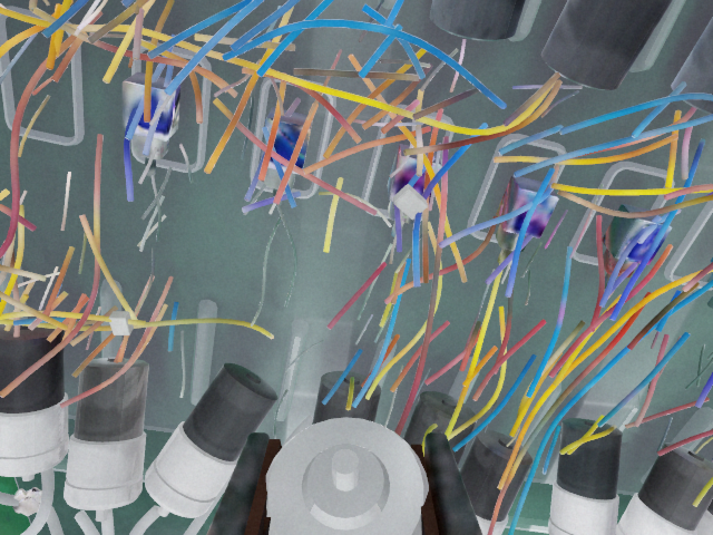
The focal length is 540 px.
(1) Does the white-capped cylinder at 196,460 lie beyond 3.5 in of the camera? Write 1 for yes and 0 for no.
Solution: 1
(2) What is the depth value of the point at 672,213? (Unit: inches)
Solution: Estimated at 6.6 in.
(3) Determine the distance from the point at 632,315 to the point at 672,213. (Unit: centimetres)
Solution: Roughly 3.5 cm in a straight line.
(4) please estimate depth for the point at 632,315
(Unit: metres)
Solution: Around 0.177 m.
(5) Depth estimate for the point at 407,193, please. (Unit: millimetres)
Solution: 135 mm, roughly.
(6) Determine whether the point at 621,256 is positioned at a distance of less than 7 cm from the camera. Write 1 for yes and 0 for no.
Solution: 0
